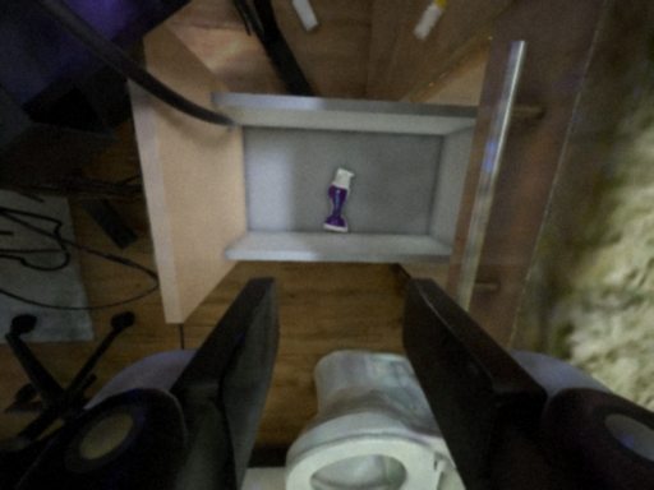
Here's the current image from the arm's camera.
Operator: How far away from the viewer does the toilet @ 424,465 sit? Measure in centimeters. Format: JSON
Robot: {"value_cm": 70.9}
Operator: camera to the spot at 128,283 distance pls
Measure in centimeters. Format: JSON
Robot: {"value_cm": 97.3}
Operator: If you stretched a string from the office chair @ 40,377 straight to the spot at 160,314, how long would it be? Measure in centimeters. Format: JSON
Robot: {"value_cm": 43.0}
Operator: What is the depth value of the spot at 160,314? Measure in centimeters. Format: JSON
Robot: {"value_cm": 101.6}
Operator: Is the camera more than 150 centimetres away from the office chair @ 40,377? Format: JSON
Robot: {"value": false}
